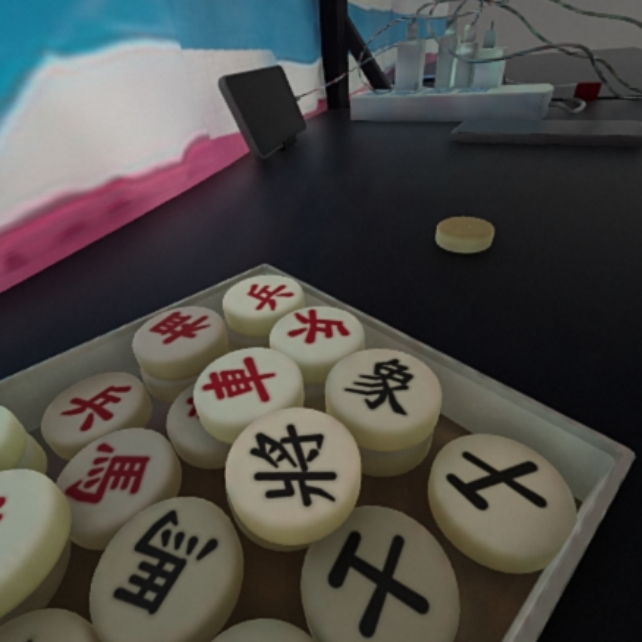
Input: At what distance from the camera does pixel (565, 142) appear in inches?
Output: 13.2 in
Input: For this image, determine the depth of pixel (169, 458). In inches, please.
Output: 3.3 in
Input: I'd like the distance from the camera to pixel (198, 34). In inches, please.
Output: 12.3 in
Input: Give the depth of pixel (201, 441) relative to the camera. In inches, please.
Output: 3.4 in
Input: Estimate depth: pixel (606, 293). In inches, please.
Output: 6.0 in
Input: Along the viewing direction, how far away is pixel (455, 474) in inches?
Output: 3.0 in
Input: Can you estimate how far pixel (455, 474) is from pixel (606, 293) in inches?
Output: 4.7 in
Input: Looking at this photo, what's the depth of pixel (35, 345) in inches?
Output: 5.7 in
